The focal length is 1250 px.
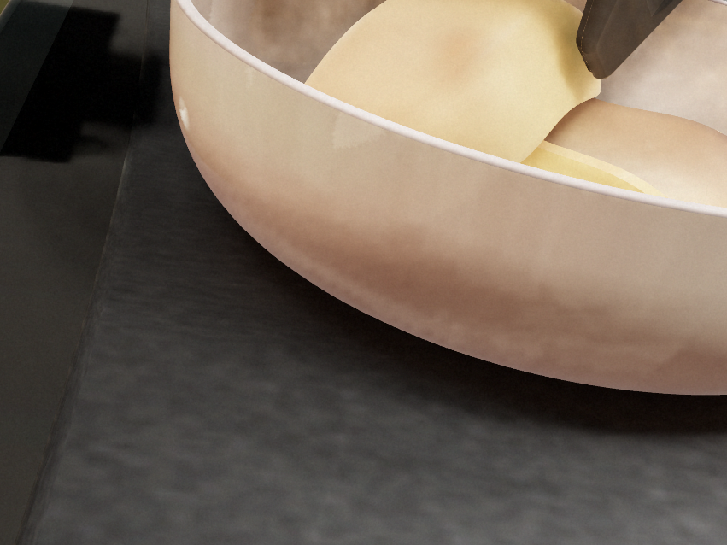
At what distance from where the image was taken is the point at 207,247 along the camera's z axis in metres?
0.167

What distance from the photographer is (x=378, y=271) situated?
0.444 feet

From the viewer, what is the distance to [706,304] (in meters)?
0.127

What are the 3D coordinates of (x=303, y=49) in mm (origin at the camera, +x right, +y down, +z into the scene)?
(-10, -37, 210)

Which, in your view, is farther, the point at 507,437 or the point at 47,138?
the point at 47,138

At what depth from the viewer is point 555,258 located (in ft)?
0.411

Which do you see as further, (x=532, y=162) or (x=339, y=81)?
(x=532, y=162)

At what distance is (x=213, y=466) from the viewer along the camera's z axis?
0.124 meters

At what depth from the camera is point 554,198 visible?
0.122 meters

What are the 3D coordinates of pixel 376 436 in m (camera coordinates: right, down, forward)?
(0.001, 0.017, 0.133)

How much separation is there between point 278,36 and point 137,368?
0.275 feet

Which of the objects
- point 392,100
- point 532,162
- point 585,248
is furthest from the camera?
point 532,162

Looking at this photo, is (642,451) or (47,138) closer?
(642,451)

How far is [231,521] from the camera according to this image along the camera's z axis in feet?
0.382

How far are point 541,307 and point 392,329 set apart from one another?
3.1cm

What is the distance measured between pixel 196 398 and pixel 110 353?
0.012 m

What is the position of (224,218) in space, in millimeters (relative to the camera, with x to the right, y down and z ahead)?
(-19, -8, 176)

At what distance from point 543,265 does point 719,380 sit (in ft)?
0.088

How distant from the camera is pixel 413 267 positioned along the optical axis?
13.2 cm

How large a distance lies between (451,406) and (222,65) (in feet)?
0.152

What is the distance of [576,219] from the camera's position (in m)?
0.123

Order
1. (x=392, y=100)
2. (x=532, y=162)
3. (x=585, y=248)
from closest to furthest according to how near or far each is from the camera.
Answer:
(x=585, y=248) < (x=392, y=100) < (x=532, y=162)

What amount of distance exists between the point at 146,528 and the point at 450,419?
39 millimetres
